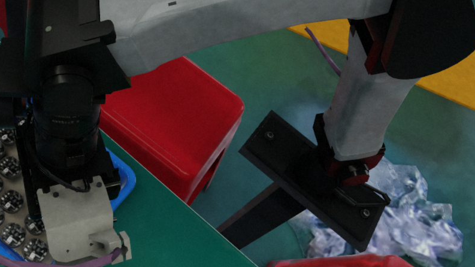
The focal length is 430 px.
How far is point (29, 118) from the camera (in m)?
0.40
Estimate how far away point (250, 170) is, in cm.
149.8
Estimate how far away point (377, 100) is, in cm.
40.0
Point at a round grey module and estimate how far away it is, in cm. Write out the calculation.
Pixel: (13, 168)
Endpoints: (1, 159), (18, 175)
Span in pixels = √((18 − 1)² + (175 − 159)²) = 23 px
Actual span ≈ 2.9 cm
Depth = focal length × actual span ÷ span in pixels = 430 × 2.9 ÷ 23 = 54.2 cm
